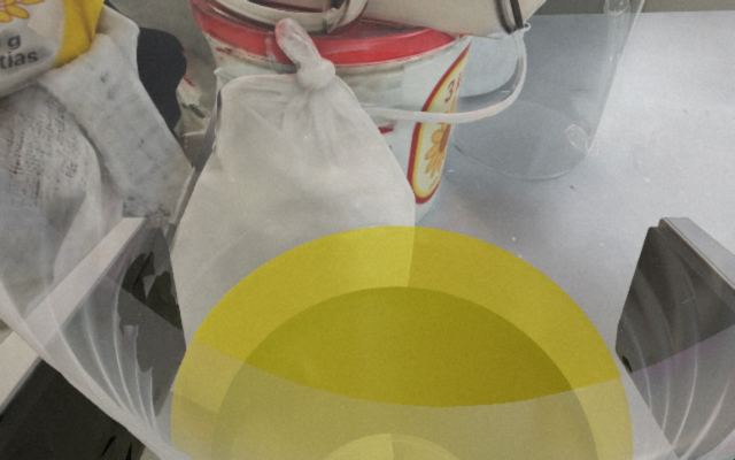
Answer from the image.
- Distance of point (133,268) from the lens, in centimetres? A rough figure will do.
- Around 7 centimetres.
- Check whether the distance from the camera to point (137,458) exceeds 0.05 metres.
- Yep.
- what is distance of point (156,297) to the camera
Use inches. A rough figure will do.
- Around 3 inches.
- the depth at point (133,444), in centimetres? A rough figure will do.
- Around 7 centimetres.
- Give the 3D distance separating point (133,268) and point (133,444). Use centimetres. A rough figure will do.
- Around 2 centimetres.
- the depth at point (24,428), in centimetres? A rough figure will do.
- Around 5 centimetres.
